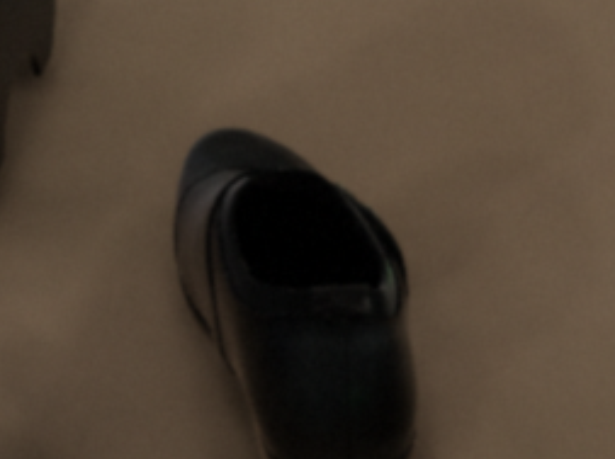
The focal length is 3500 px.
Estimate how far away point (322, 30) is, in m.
1.799
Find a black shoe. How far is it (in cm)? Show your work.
Position in the image: (258, 273)
Edges: (221, 357), (405, 274)
Apparent size = √((405 - 221)² + (357 - 274)²) = 202 px
Physical size ≈ 8.6 cm
Depth = focal length · physical size / apparent size = 3500 · 8.6 / 202 = 149.0 cm
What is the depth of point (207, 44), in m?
1.788
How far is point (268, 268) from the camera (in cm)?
159.4
